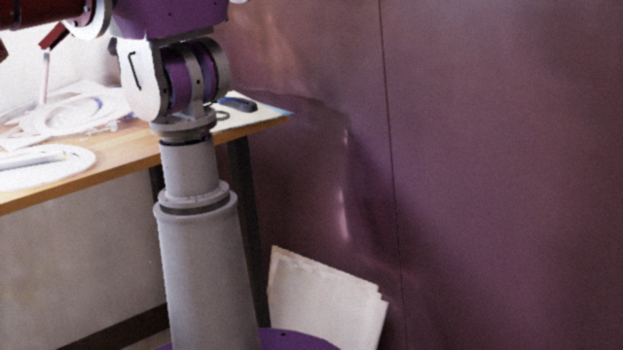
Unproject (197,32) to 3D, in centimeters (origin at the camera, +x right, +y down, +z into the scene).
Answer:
(-20.3, -25.3, 181.1)

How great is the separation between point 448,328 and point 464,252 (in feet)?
0.728

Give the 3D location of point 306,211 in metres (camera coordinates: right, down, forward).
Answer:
(-0.014, 0.096, 2.698)

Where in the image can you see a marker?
[4, 166]

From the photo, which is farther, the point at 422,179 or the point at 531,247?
the point at 422,179

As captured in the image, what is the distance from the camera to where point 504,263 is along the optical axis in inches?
86.43

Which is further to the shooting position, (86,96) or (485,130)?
(86,96)

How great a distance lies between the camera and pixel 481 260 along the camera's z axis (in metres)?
2.247

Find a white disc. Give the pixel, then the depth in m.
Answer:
[89,156], 2.221 m

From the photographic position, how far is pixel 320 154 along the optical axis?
2.578m

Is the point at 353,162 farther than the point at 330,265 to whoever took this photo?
No

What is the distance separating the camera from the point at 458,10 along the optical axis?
208.6 centimetres

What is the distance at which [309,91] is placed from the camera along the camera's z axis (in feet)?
8.337

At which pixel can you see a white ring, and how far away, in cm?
[119,91], 256.0 cm

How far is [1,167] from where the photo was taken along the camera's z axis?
7.161ft

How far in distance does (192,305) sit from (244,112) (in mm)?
638

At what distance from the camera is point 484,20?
6.702ft

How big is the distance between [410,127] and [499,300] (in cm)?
43.1

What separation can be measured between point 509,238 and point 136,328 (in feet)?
4.213

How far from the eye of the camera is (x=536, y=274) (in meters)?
2.133
